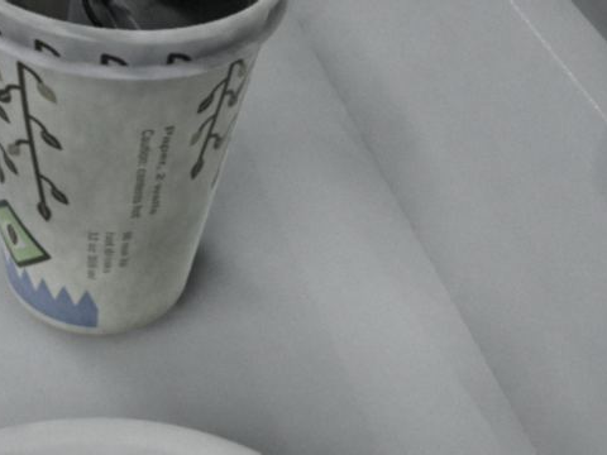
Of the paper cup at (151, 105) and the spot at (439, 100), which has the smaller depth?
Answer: Of the paper cup at (151, 105) and the spot at (439, 100), the lower depth value goes to the paper cup at (151, 105).
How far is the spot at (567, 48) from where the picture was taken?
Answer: From where the picture was taken, the spot at (567, 48) is about 276 millimeters away.
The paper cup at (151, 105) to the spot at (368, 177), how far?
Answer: Taking depth into account, the paper cup at (151, 105) and the spot at (368, 177) are 163 millimeters apart.
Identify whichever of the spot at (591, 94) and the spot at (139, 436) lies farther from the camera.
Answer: Between the spot at (591, 94) and the spot at (139, 436), the greater distance from the camera belongs to the spot at (591, 94).
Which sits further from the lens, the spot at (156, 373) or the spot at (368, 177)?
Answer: Between the spot at (368, 177) and the spot at (156, 373), the more distant from the lens is the spot at (368, 177).
